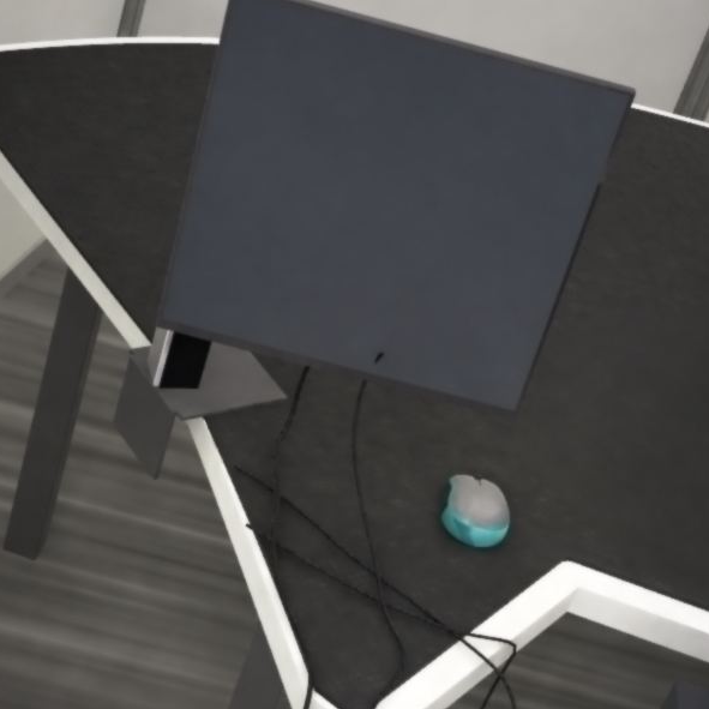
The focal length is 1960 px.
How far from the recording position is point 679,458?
6.864ft

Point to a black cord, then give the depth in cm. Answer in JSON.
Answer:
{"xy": [277, 582], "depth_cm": 175.8}

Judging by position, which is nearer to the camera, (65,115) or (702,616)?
(702,616)

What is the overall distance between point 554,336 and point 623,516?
298mm

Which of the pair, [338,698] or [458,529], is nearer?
[338,698]

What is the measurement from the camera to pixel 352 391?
202.7 centimetres

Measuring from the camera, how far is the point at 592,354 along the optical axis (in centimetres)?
220.7

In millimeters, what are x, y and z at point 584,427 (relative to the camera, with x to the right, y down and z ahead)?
(245, 78, 2090)

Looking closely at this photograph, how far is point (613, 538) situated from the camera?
6.407ft

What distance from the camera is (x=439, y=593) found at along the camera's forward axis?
1816mm

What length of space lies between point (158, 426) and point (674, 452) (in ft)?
1.838

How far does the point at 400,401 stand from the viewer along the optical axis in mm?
2037

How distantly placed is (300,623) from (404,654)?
3.78 inches

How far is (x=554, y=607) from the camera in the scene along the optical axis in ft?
6.104

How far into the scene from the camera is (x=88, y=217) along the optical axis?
2.156 m

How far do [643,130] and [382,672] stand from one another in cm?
118.7

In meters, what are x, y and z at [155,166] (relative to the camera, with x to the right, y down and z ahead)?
(-0.232, -0.219, 2.280)

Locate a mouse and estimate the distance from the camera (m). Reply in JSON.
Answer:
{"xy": [468, 523], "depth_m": 1.872}

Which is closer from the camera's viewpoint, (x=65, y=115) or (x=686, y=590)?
(x=686, y=590)
